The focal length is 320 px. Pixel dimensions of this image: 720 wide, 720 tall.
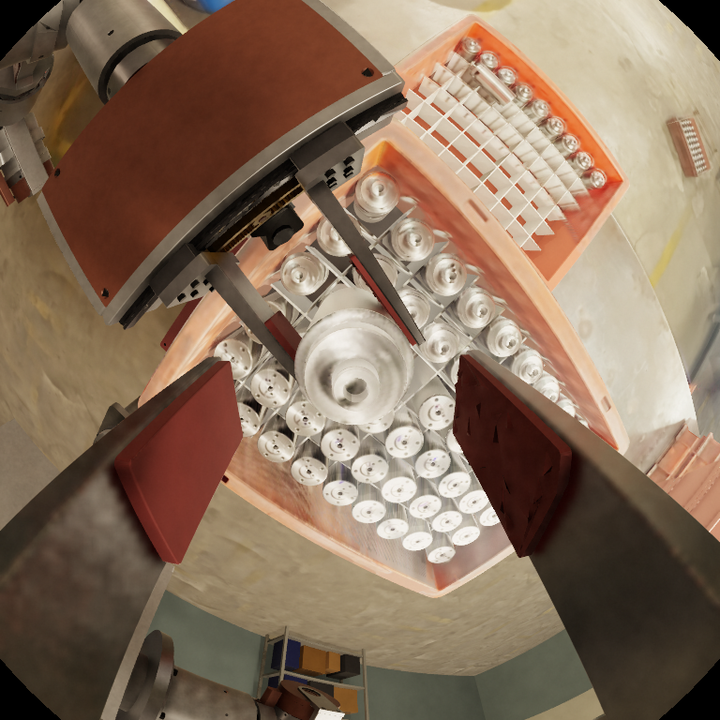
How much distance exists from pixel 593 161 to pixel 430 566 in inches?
30.56

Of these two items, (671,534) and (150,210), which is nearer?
(671,534)

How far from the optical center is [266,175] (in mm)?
100

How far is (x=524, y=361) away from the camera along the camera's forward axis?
294 mm

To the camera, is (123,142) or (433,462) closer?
(123,142)

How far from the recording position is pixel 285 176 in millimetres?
101

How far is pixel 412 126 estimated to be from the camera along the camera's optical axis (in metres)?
0.456

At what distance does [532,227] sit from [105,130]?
63.3cm

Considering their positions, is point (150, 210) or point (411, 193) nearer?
point (150, 210)

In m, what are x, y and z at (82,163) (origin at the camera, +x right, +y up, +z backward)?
(-0.118, 0.084, -0.082)

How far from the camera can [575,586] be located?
0.090 feet

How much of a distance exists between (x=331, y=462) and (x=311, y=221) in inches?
9.75

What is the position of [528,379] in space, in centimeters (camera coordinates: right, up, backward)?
(17.3, -2.0, -30.0)

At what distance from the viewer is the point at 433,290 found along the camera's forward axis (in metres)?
0.279

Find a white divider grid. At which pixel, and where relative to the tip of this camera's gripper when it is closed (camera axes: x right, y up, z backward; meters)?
(538, 154), offset (0.338, 0.394, -0.376)

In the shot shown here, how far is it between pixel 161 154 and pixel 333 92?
6.6 cm

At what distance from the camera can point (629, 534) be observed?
0.021m

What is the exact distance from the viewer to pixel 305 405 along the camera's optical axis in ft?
0.956
